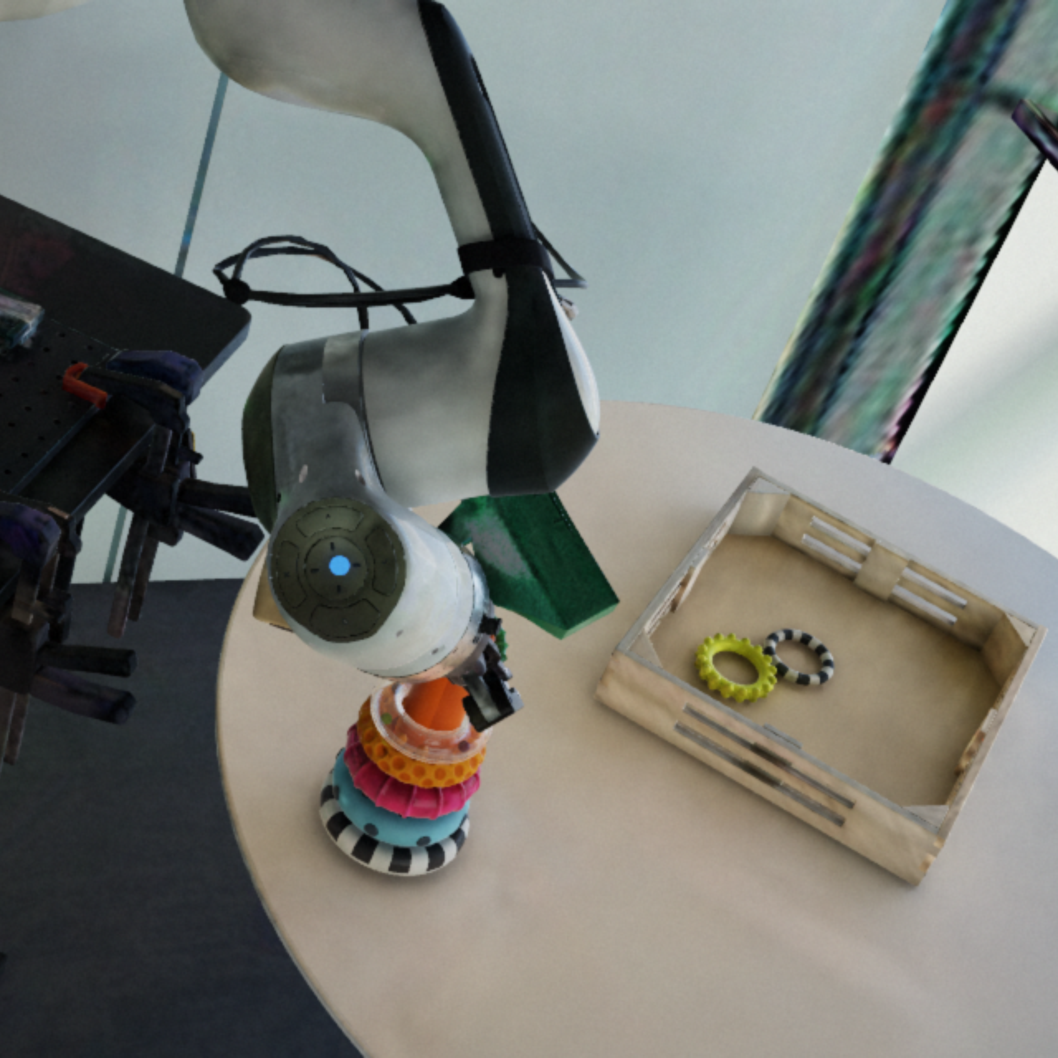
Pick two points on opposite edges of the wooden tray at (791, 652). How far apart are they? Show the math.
Actual size ≈ 28.0 cm
Edge pixels: (664, 582), (985, 759)
Apparent size = sqrt((985 - 664)^2 + (759 - 582)^2) = 367 px
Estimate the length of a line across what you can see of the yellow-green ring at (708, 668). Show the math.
Actual size ≈ 6.7 cm
Edge pixels: (698, 646), (772, 689)
Apparent size = sqrt((772 - 698)^2 + (689 - 646)^2) = 86 px
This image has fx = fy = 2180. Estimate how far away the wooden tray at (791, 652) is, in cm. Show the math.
Depth = focal length * actual size / apparent size = 2180 * 28.0 / 367 = 166.3 cm
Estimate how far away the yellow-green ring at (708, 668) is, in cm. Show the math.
Depth = focal length * actual size / apparent size = 2180 * 6.7 / 86 = 169.8 cm
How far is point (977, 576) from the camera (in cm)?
193.6
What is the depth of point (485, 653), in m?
1.337
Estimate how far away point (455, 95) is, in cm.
110.4
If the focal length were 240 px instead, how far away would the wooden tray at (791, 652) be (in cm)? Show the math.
Depth = focal length * actual size / apparent size = 240 * 28.0 / 367 = 18.3 cm
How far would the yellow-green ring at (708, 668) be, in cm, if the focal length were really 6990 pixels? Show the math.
Depth = focal length * actual size / apparent size = 6990 * 6.7 / 86 = 544.6 cm
